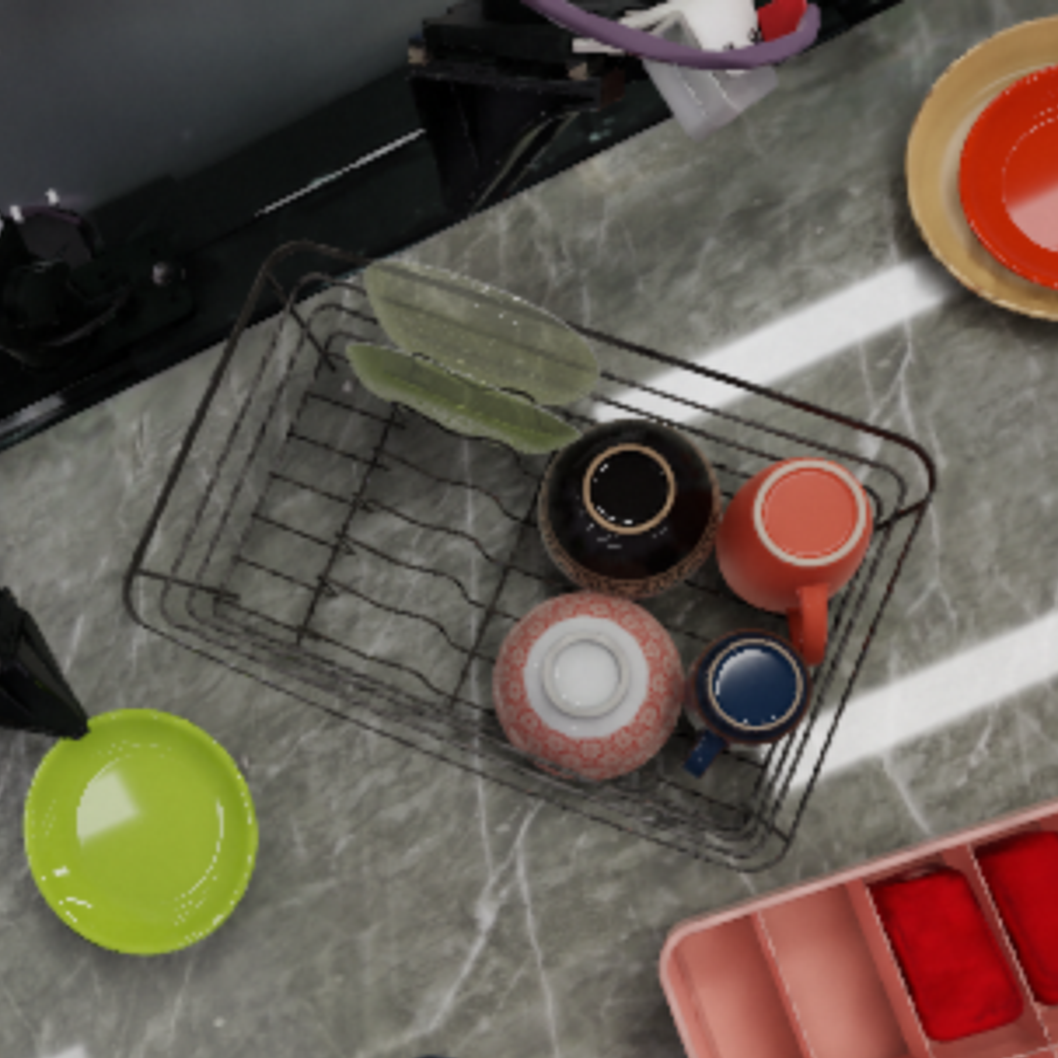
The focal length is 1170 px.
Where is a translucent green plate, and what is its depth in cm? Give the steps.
Location: (466, 333)
Opposite edges: (367, 286), (600, 379)
Size in pixels = √((600 - 367)² + (379 - 286)²) = 251 px
Actual size ≈ 14.1 cm
Depth = focal length · actual size / size in pixels = 1170 · 14.1 / 251 = 65.7 cm
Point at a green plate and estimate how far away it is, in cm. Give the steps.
Location: (144, 787)
Opposite edges: (141, 709), (141, 953)
Size in pixels = 953 - 709 = 244 px
Actual size ≈ 15.1 cm
Depth = focal length · actual size / size in pixels = 1170 · 15.1 / 244 = 72.4 cm
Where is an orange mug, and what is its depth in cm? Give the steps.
Location: (811, 522)
Opposite edges: (719, 522), (851, 576)
Size in pixels = √((851 - 719)² + (576 - 522)²) = 143 px
Actual size ≈ 8.0 cm
Depth = focal length · actual size / size in pixels = 1170 · 8.0 / 143 = 65.5 cm
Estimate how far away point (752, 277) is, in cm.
76.8
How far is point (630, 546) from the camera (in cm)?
67.7
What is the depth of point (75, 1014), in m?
0.77
